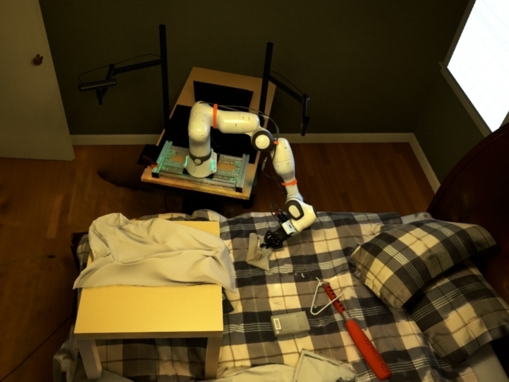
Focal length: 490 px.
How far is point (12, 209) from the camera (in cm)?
350.5
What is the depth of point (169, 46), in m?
3.500
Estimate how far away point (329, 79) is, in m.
3.868
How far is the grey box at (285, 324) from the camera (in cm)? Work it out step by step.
Actual size ≈ 18.0 cm
Opposite edges: (272, 326), (308, 321)
Size in the image = √((308 - 272)² + (326 - 321)²) = 36 px
Distance from the camera = focal length · actual size / size in the image = 490 · 18.0 / 36 = 245.0 cm
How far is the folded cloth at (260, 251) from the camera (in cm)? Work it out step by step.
Actual size ≈ 12.3 cm
Opposite edges: (248, 249), (270, 253)
Size in the image = √((270 - 248)² + (253 - 249)²) = 22 px
Distance from the camera = focal length · actual size / size in the image = 490 · 12.3 / 22 = 274.0 cm
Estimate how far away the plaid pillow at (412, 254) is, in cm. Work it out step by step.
Actual size ≈ 60.4 cm
Opposite edges: (366, 285), (460, 222)
Size in the image = √((460 - 366)² + (285 - 222)²) = 113 px
Distance from the camera = focal length · actual size / size in the image = 490 · 60.4 / 113 = 261.9 cm
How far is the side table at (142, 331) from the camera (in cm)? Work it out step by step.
Actual size ≈ 54.9 cm
Opposite edges: (74, 331), (223, 331)
Size in the image = 223 - 74 = 149 px
Distance from the camera = focal length · actual size / size in the image = 490 · 54.9 / 149 = 180.5 cm
